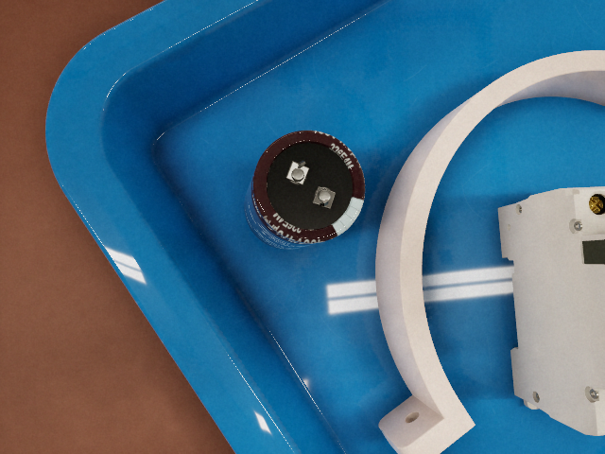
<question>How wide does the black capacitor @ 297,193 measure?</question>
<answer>3.1 centimetres.</answer>
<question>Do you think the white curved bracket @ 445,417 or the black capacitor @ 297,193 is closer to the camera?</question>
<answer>The black capacitor.</answer>
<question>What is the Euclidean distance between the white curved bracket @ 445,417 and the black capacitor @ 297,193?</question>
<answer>8.7 centimetres.</answer>
